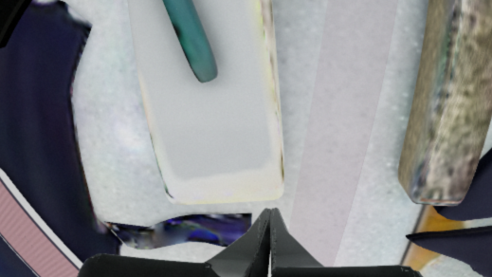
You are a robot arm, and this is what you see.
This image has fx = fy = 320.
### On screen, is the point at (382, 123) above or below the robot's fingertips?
Above

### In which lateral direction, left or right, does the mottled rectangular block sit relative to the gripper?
Right

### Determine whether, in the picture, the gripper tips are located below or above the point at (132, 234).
Above

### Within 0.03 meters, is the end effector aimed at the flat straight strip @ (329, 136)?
No

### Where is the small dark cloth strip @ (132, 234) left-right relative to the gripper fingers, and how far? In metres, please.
0.139 meters to the left

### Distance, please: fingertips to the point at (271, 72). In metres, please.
0.077 meters

